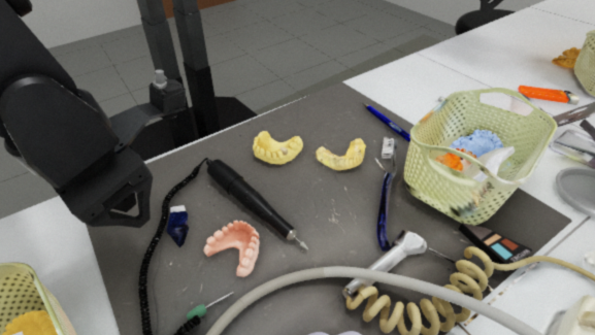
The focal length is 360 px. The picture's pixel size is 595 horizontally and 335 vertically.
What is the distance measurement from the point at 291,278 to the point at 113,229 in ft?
0.764

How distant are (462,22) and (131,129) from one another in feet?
5.068

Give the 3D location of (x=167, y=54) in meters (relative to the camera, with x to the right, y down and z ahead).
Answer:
(-0.356, -0.307, 0.919)

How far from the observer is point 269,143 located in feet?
1.786

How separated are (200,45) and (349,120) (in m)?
0.581

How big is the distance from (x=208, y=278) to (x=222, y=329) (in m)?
0.062

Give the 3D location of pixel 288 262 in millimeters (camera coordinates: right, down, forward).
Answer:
(-14, 106, 413)

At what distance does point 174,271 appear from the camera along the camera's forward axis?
39.8 centimetres

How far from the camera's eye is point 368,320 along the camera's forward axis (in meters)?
0.355

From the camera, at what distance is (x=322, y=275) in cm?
38.7

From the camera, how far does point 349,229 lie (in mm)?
449

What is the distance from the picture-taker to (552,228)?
461mm

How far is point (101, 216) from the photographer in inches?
11.30

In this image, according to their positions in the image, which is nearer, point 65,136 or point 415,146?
point 65,136

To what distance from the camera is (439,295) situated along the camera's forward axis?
347mm

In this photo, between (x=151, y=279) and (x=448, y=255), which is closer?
(x=151, y=279)

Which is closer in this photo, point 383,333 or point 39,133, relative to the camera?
point 39,133
